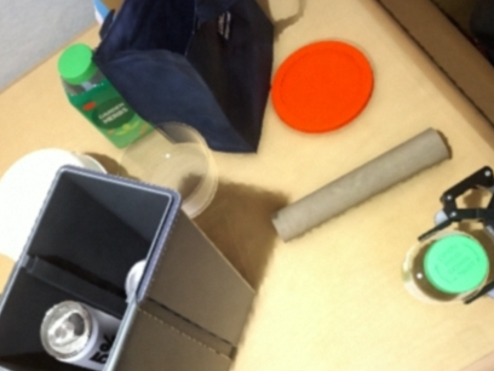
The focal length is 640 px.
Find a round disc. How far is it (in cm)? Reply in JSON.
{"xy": [322, 73], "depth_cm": 98.9}
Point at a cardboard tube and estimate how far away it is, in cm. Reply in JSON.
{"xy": [338, 203], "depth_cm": 88.1}
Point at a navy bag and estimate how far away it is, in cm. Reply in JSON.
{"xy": [178, 27], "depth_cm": 100.7}
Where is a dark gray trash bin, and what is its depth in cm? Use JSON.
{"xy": [202, 287], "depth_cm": 73.4}
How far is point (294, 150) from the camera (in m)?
0.97
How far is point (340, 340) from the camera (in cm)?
86.1
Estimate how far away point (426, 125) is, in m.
0.91
